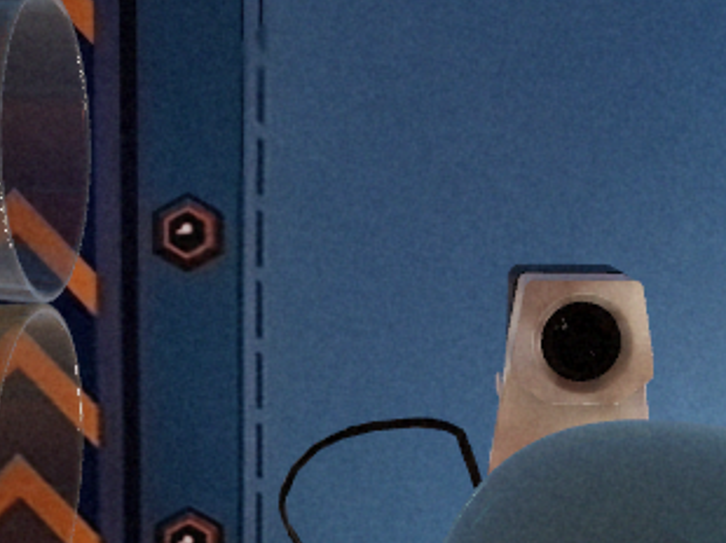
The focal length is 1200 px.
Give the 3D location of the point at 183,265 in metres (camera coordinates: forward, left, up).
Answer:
(0.747, 0.110, 0.004)

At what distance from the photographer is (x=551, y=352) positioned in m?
0.296

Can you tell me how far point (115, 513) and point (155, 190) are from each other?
0.204 meters

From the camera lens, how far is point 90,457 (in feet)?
2.492

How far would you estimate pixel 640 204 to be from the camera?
736mm

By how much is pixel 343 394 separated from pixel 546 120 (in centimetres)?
21.1

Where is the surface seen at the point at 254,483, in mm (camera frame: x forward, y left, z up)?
(757, 68, -133)

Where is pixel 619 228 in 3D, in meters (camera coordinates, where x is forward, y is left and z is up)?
(0.738, -0.159, 0.027)

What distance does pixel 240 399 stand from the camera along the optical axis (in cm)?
75.3

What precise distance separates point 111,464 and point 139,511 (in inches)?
1.35

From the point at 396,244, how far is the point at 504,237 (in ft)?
0.219

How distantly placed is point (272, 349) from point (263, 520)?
0.356 ft

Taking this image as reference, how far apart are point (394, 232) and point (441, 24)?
13.0 cm

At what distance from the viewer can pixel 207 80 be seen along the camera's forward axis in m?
0.737

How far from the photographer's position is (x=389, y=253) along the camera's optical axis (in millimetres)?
744

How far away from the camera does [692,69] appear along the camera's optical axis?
28.63 inches

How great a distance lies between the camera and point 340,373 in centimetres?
75.0

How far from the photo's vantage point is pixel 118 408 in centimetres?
75.6
